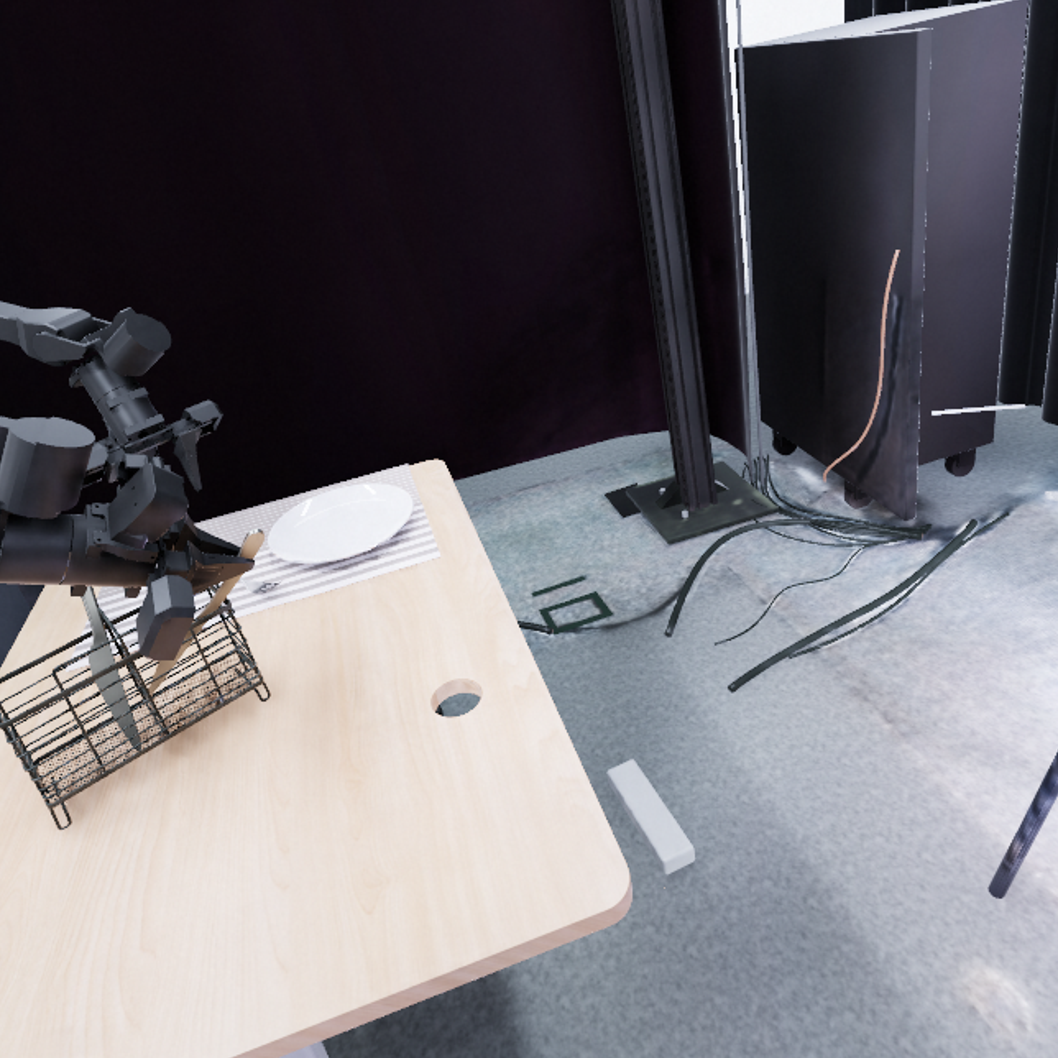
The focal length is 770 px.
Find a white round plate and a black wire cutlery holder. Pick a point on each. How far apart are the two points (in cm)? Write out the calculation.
White round plate: at (363, 523), depth ≈ 108.5 cm
Black wire cutlery holder: at (32, 764), depth ≈ 70.6 cm
Difference across the image ≈ 29.1 cm
Depth difference = 108.5 - 70.6 = 37.9 cm
Straight-line distance = √(difference across the image² + depth difference²) = √(29.1² + 37.9²) = 47.8 cm
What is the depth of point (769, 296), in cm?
201.0
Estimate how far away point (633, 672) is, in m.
1.580
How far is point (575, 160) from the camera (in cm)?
186.8
